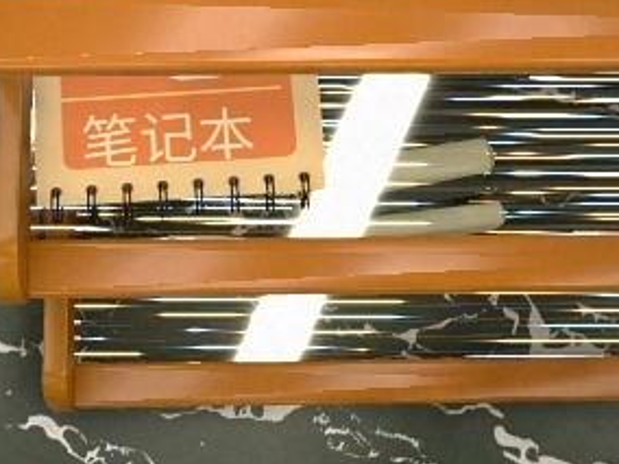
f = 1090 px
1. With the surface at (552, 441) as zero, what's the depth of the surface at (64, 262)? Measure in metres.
-0.168
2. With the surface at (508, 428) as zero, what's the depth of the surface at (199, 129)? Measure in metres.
-0.160
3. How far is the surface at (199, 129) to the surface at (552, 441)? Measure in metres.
0.265
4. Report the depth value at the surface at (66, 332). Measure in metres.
0.495
